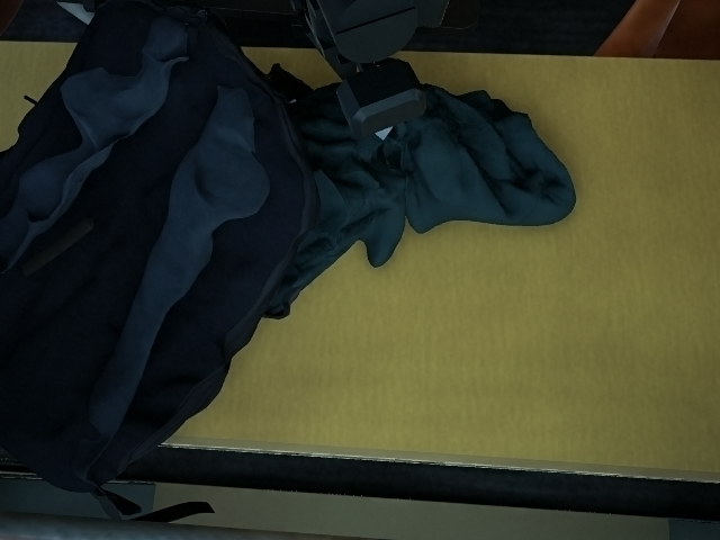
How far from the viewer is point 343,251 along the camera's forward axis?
0.747m

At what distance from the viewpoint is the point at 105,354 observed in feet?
2.323

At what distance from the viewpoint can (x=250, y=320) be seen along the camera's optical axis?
0.691 meters

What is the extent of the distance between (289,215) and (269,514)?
3.170ft

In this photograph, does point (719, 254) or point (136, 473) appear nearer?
point (719, 254)

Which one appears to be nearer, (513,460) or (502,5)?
(513,460)

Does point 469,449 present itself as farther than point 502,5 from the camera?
No

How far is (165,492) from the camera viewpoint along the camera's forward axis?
1.467 metres

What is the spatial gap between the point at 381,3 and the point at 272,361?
0.417 metres

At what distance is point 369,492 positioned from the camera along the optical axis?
147.5 cm

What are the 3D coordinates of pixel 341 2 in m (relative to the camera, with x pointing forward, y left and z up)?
(0.487, 0.012, 0.169)

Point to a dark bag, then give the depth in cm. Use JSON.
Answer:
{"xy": [141, 333], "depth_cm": 65.9}

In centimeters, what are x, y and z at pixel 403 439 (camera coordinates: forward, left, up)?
(76.6, -4.3, -16.8)

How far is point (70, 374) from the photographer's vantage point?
0.708 m

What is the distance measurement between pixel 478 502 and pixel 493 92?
2.867 ft

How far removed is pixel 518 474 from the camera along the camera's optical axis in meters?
1.469

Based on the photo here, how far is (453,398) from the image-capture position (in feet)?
2.541

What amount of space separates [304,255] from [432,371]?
17.9 cm
